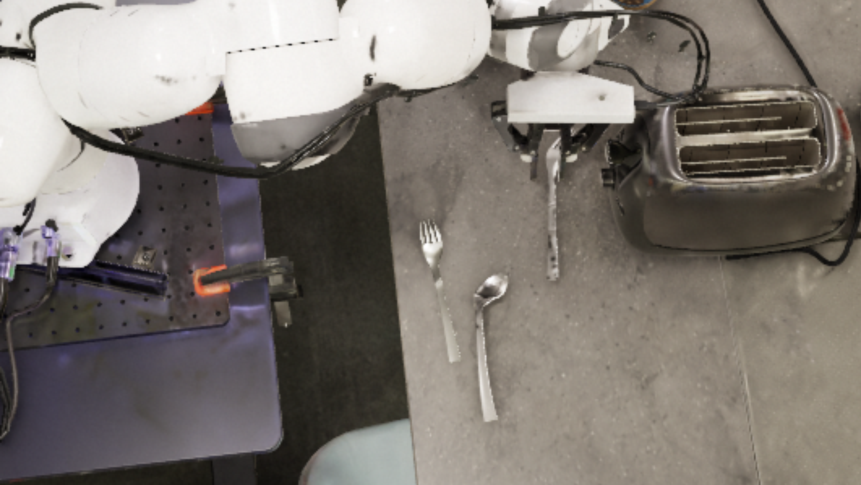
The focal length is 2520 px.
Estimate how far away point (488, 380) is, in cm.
277.1
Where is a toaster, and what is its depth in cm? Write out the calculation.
Location: (792, 195)
Opposite edges: (598, 179), (855, 160)
Size in pixels = √((855 − 598)² + (179 − 160)²) = 258 px
Real size ≈ 28.8 cm
Depth = focal length × real size / size in pixels = 2520 × 28.8 / 258 = 281.3 cm
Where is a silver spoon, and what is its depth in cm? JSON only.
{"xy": [495, 283], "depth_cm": 281.7}
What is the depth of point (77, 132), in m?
2.344
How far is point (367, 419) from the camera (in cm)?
373.4
